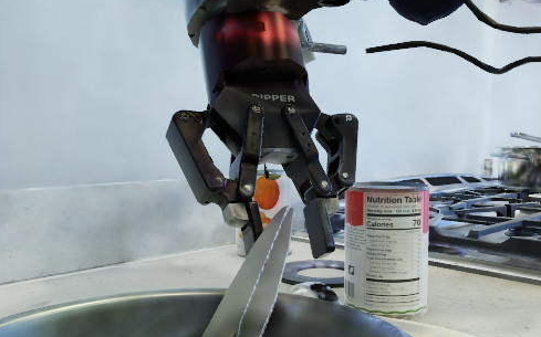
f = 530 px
Given the can at (404, 207) and the spot at (383, 333), return the one closer to the camera.
the spot at (383, 333)

Camera-to-spot at (284, 335) range (centimetres)?
~25.2 centimeters

How far is the spot at (298, 81) from me, looking through this camera (centimetres)?
~39.2 centimeters

